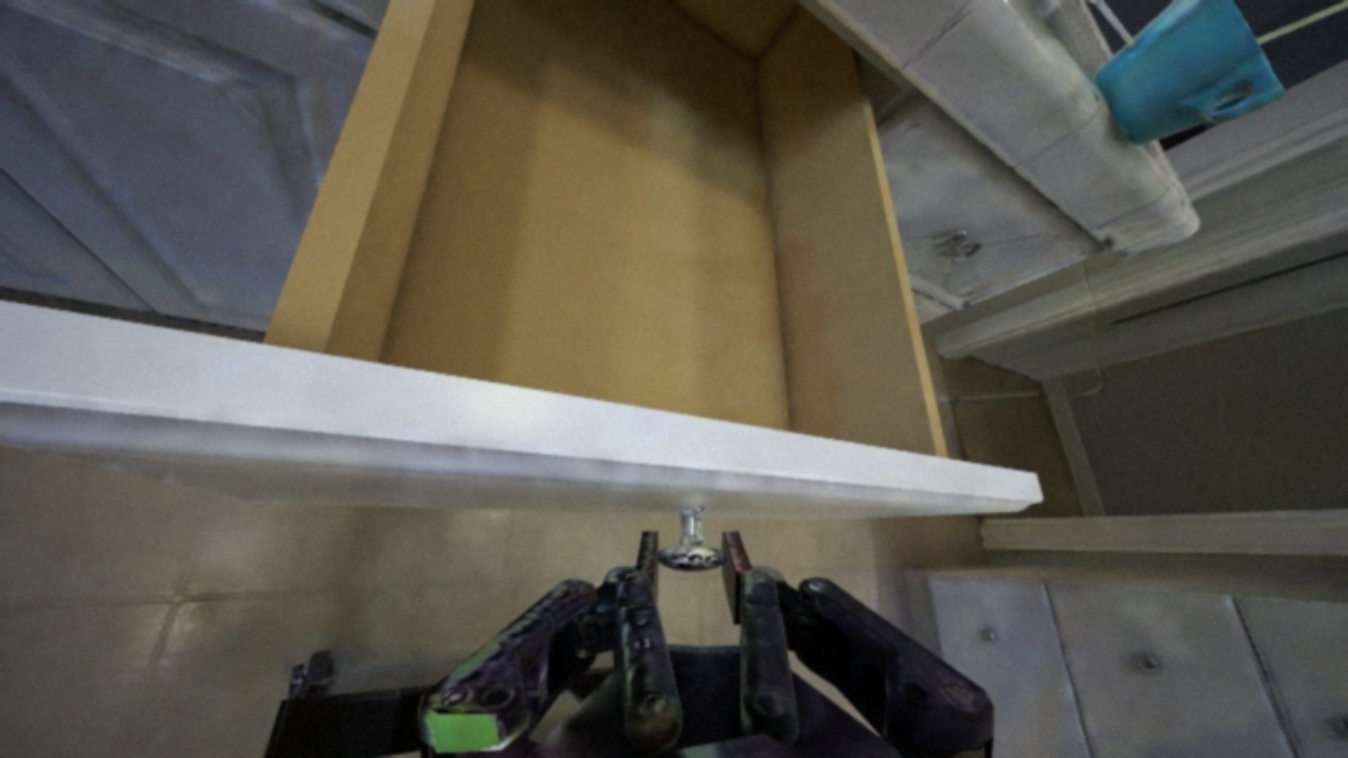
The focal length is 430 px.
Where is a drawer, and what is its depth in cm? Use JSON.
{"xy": [632, 169], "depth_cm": 31.7}
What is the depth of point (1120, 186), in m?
0.38
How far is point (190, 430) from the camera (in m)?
0.07
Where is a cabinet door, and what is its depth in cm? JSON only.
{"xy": [74, 269], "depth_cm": 52.1}
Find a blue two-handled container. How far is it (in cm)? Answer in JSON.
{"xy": [1154, 86], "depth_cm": 29.8}
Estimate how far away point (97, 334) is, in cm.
6.6
